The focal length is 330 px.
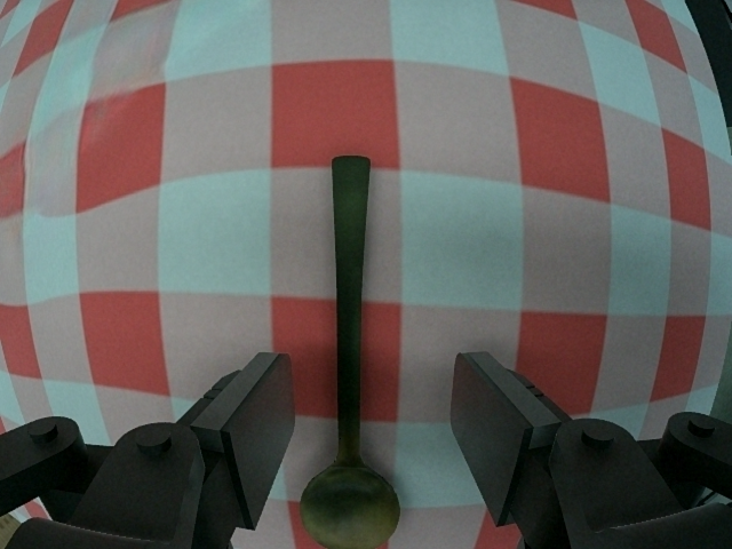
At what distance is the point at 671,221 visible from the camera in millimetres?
94

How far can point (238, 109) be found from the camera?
89 millimetres

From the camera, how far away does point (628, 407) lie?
0.102 meters

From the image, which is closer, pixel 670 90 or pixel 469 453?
pixel 469 453

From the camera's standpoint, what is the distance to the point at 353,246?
91mm

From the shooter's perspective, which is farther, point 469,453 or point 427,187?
point 427,187

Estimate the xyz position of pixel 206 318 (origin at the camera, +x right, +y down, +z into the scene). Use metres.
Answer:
(-0.051, 0.014, 0.096)

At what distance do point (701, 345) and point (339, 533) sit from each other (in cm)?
18.8

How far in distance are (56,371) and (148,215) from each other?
9.3 cm

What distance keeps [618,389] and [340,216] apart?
0.415 ft

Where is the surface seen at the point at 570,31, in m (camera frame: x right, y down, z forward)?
(0.080, -0.095, 0.086)

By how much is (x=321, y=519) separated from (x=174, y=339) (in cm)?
8.3

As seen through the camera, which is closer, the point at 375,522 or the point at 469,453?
the point at 469,453

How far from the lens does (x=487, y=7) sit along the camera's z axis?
0.280 feet

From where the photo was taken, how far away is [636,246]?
0.311ft

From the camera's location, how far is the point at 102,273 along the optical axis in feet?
0.307

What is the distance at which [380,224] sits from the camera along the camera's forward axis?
0.093 metres

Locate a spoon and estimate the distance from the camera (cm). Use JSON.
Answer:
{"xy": [359, 508], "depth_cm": 10.0}
